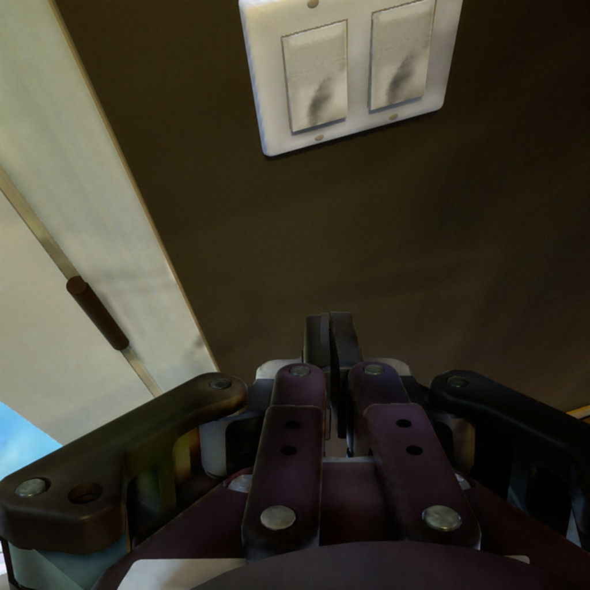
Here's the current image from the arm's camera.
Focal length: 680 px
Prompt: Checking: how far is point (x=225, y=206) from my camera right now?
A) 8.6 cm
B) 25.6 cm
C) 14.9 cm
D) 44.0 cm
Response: D) 44.0 cm

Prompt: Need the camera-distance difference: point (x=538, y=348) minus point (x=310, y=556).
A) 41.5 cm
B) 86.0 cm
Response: B) 86.0 cm

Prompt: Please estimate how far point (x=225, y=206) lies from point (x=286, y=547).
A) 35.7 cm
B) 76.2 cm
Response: A) 35.7 cm

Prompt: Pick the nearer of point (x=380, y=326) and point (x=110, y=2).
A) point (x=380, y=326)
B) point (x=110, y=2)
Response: B) point (x=110, y=2)

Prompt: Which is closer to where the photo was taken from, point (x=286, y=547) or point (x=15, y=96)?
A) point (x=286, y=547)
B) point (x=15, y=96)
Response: A) point (x=286, y=547)

